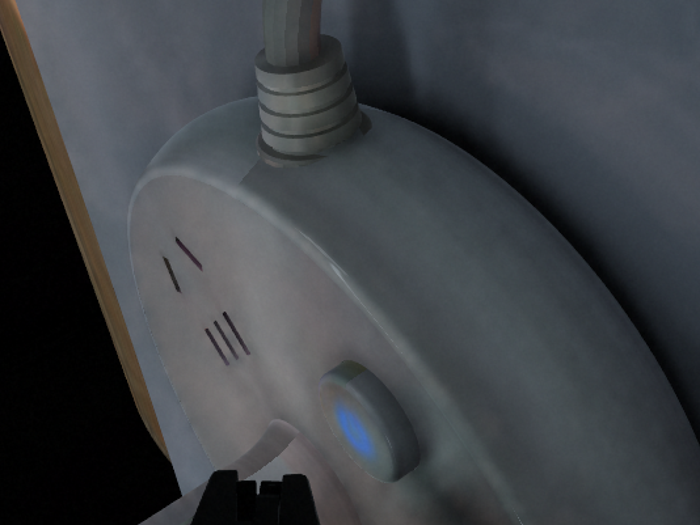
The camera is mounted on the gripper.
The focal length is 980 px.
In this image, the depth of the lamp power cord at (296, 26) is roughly eleven centimetres.
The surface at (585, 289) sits eleven centimetres from the camera.
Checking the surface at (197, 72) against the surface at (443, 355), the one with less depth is the surface at (443, 355).
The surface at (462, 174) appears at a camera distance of twelve centimetres.
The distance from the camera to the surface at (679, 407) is twelve centimetres.
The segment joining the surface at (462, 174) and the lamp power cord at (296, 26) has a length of three centimetres.
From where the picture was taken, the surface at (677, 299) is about eleven centimetres away.
